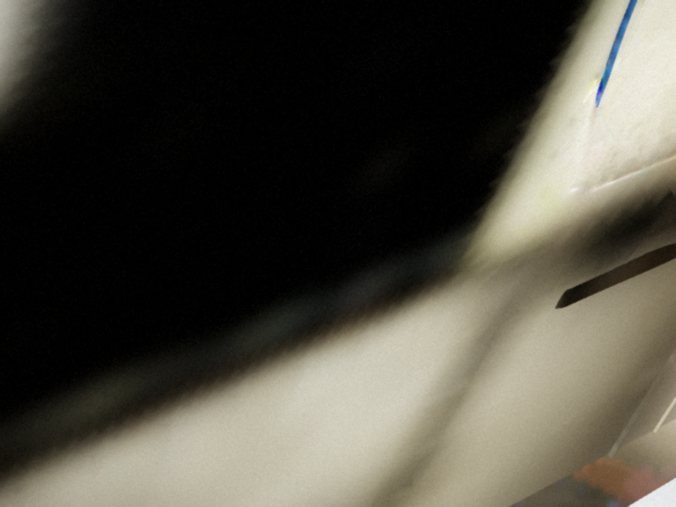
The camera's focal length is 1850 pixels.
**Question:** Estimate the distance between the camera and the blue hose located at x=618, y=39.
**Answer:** about 2.13 meters

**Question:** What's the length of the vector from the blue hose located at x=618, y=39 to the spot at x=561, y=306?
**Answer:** about 0.62 meters

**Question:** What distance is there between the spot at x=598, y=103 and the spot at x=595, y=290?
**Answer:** about 0.52 meters

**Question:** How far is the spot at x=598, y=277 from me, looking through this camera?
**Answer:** about 2.68 meters

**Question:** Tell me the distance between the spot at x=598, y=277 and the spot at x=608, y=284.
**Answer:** about 0.04 meters

